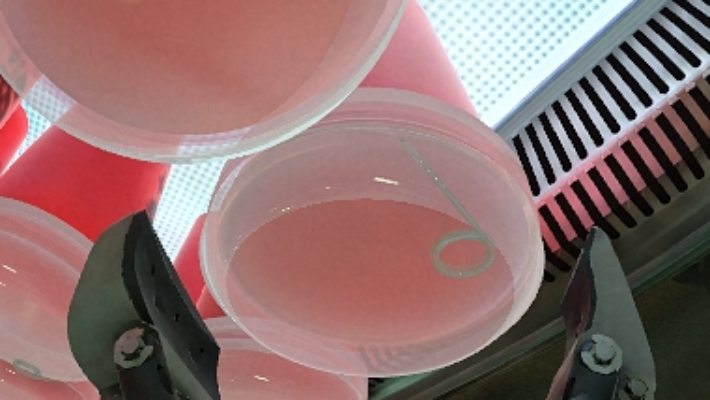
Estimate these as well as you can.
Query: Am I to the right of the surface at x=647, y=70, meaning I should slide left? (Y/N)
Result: N
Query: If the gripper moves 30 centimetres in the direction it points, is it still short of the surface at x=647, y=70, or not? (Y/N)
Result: N
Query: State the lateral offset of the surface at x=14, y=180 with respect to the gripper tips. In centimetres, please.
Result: Left: 13.5 centimetres
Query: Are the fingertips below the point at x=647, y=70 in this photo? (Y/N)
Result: Y
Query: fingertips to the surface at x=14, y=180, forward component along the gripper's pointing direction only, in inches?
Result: Approximately 0.5 inches
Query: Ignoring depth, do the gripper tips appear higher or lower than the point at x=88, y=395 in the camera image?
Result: Higher
